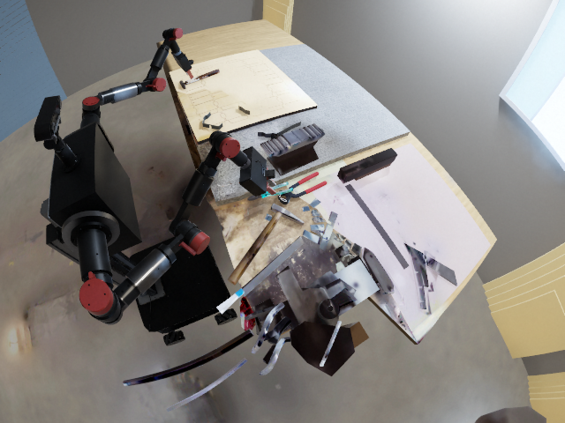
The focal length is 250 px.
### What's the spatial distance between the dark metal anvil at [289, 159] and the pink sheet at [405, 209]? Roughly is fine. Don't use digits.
fifty-three centimetres

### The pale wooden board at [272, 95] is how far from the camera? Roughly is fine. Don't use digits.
one hundred twenty-two centimetres

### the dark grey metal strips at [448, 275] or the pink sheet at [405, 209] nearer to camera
the dark grey metal strips

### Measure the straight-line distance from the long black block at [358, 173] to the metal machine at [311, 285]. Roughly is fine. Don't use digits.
fifty centimetres

